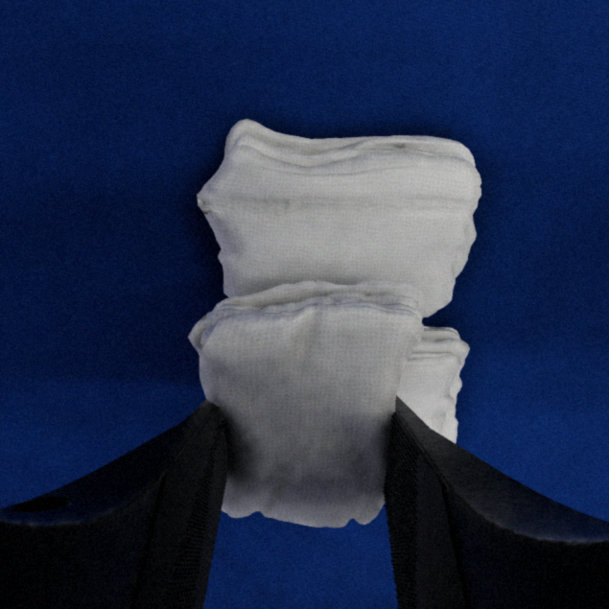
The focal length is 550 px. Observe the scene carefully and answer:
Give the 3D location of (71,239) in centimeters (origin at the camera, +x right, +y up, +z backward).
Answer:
(-7.5, 2.1, -17.6)

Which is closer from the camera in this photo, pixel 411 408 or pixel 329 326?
pixel 329 326

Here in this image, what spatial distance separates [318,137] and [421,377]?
0.08m

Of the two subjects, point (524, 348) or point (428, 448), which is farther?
point (524, 348)

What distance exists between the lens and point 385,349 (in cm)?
11.8

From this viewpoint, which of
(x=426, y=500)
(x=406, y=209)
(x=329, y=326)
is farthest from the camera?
(x=406, y=209)

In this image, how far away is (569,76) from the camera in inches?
5.93

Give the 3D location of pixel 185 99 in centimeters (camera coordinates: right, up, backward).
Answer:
(-3.4, 5.8, -15.6)

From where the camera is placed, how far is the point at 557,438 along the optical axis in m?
0.21

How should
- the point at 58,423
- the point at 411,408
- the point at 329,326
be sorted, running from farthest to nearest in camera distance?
the point at 58,423, the point at 411,408, the point at 329,326

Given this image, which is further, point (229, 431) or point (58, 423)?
point (58, 423)

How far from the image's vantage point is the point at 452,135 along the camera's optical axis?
0.16 metres

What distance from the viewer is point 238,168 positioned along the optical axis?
5.77 inches

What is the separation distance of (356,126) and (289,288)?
5.8 centimetres

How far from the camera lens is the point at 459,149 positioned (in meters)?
0.15

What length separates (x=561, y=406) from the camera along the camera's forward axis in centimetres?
20.4

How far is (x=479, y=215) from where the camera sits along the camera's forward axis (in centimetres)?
17.0

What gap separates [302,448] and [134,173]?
0.319ft

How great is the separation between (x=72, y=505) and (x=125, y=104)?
0.400ft

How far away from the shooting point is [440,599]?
8.5 centimetres

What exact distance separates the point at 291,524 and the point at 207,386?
0.14m

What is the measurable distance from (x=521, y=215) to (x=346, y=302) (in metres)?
0.08

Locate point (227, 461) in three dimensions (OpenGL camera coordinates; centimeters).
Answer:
(-1.9, -4.0, -13.9)
